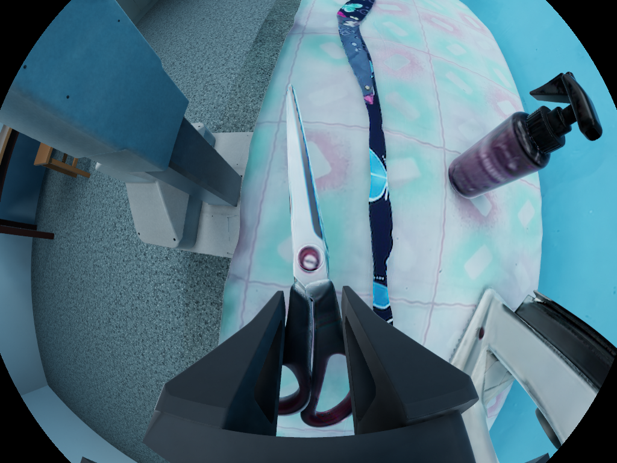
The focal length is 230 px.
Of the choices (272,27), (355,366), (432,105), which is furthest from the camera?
(272,27)

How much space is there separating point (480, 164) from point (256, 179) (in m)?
0.192

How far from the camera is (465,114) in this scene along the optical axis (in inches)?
7.86

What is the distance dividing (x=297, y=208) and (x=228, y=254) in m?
0.749

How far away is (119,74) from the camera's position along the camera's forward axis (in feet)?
0.608

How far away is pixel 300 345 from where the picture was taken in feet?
0.346

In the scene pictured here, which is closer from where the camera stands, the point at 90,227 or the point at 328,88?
the point at 328,88

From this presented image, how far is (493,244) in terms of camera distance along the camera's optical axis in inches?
7.23

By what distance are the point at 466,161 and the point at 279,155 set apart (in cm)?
16.7

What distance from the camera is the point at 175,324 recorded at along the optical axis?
3.332 ft

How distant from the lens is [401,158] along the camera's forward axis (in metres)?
0.196

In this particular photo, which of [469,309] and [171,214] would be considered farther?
[171,214]

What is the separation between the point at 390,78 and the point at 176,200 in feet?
2.315

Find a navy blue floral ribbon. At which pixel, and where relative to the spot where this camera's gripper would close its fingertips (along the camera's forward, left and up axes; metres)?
(362, 56), offset (0.097, -0.061, 0.238)

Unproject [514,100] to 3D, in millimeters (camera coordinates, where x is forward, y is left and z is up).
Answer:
(201, -307, 195)

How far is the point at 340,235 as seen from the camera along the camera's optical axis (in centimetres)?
19.1

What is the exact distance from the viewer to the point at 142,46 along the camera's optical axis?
0.658ft

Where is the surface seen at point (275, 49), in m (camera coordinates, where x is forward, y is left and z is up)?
(1.172, 0.222, 1.206)

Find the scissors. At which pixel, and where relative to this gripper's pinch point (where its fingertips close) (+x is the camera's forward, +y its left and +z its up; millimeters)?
(311, 216), offset (-5, 1, 40)

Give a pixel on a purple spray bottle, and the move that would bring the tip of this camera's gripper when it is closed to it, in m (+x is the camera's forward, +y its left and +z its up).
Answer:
(484,175), offset (0.029, -0.137, 0.078)
